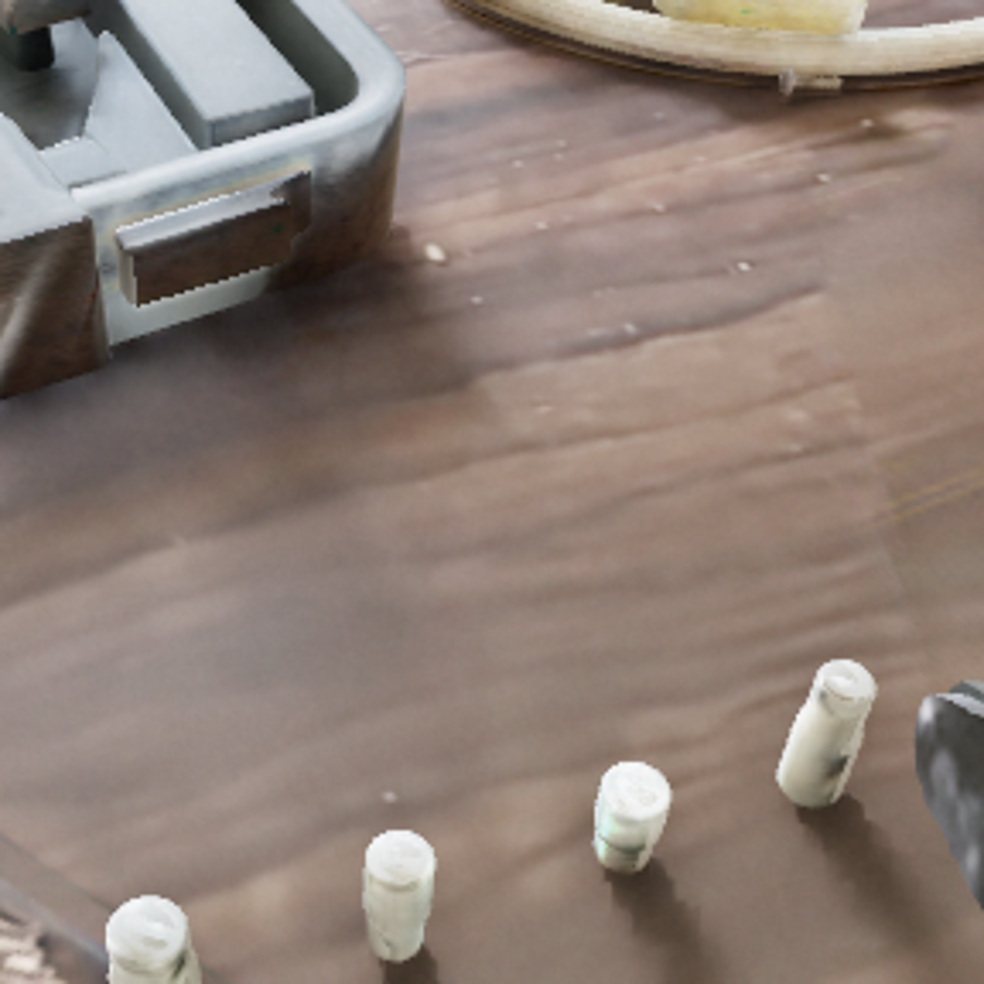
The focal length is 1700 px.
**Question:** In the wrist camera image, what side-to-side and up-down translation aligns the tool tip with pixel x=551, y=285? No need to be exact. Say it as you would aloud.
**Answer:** Three centimetres to the right, zero centimetres up

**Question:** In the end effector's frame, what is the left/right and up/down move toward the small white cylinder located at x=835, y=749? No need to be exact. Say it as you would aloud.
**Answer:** Six centimetres to the right, four centimetres down

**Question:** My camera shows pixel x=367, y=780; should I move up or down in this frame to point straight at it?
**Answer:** Down

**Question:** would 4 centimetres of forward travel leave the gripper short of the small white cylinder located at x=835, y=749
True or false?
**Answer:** True

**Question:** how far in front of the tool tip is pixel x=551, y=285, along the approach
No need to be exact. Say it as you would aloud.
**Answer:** Seventeen centimetres

